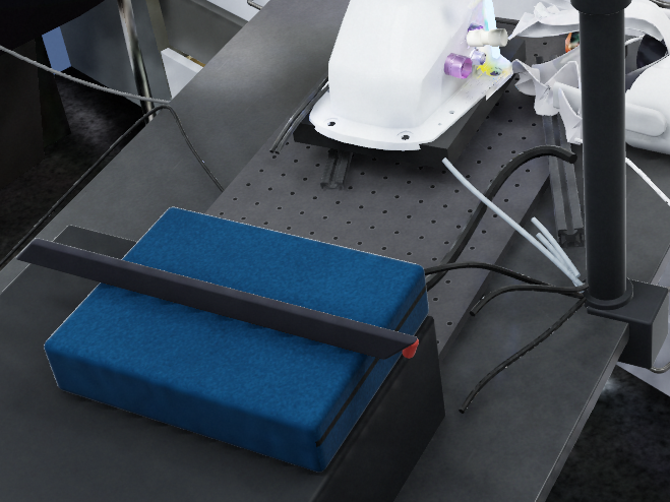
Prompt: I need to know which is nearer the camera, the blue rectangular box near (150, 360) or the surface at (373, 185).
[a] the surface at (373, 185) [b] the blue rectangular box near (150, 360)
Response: b

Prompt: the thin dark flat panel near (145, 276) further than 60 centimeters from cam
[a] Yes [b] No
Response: a

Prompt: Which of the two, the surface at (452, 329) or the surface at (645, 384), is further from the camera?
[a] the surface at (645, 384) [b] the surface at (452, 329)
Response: a

